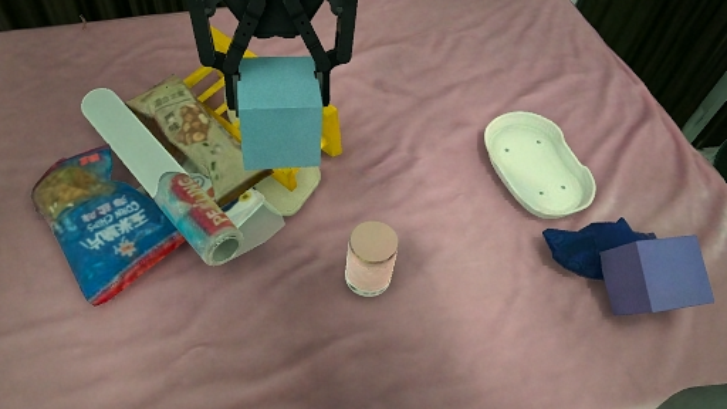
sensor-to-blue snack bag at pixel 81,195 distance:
62.8 centimeters
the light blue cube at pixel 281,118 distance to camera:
48.0 centimeters
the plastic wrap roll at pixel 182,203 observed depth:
60.1 centimeters
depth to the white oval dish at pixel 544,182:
73.1 centimeters
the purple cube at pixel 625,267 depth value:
60.1 centimeters
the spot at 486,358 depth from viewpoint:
59.3 centimeters
